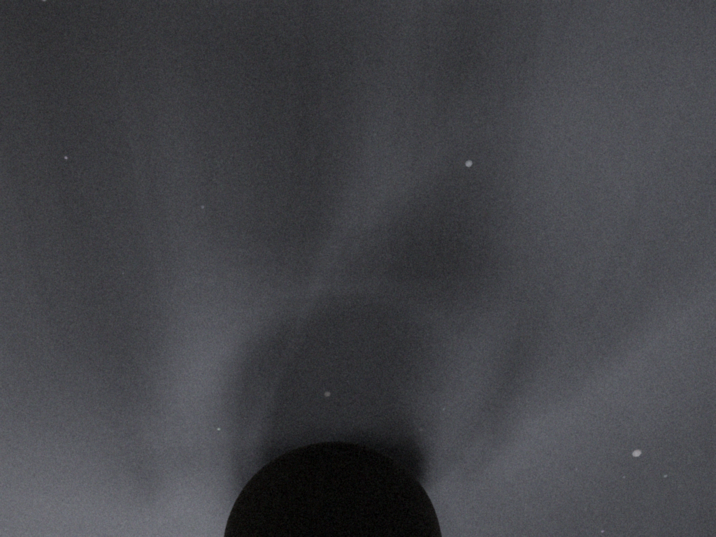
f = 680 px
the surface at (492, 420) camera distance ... 17.2 cm
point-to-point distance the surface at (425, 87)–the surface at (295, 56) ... 2.6 cm
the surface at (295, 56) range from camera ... 13.1 cm
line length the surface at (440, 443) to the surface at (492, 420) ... 1.5 cm
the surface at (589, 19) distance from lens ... 13.1 cm
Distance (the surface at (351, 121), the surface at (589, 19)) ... 5.0 cm
